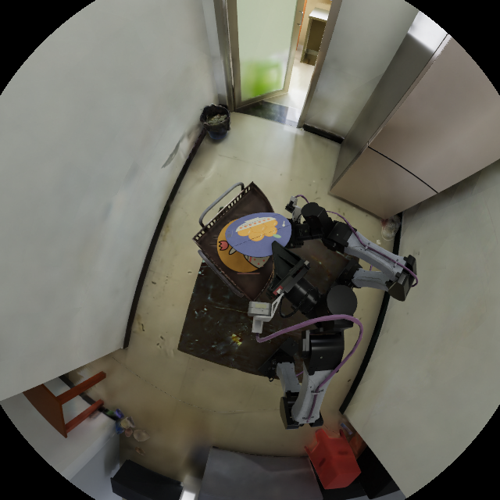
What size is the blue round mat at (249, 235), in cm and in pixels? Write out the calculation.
True span ≈ 15.6 cm
Edge pixels: (225, 235), (291, 235)
Apparent span = 291 − 225 = 66 px
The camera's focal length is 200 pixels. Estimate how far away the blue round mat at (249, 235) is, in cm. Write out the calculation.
Distance = focal length × true span / apparent span = 200 × 15.6 / 66 = 47.3 cm
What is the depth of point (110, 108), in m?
0.64
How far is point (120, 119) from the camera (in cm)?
73.7
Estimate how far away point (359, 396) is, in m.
1.25
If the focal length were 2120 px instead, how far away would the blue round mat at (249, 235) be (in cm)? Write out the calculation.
Distance = focal length × true span / apparent span = 2120 × 15.6 / 66 = 501.1 cm
